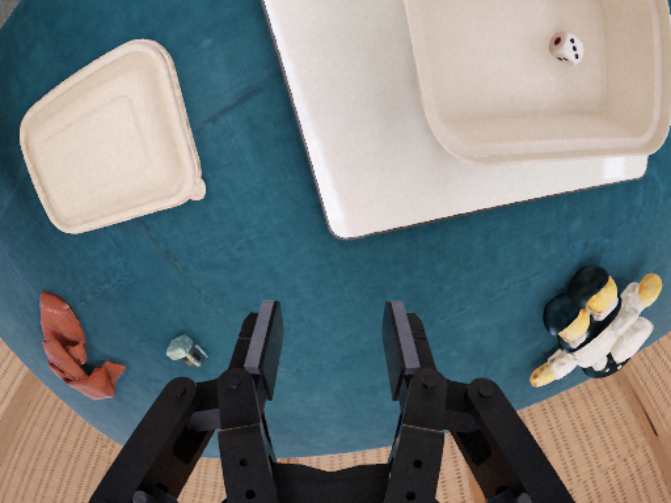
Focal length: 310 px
> If I'm looking through this camera, how far away is the reddish brown cloth @ (68, 342)?
29 centimetres
> What's the distance from my viewpoint to the surface at (370, 185)?
19 centimetres
> Is the gap between the camera and the small white die @ (562, 43) smaller than 22 centimetres? (yes/no)
Yes
> How far does the small pencil sharpener @ (176, 349) sit from the small white die @ (562, 43)?
39 centimetres
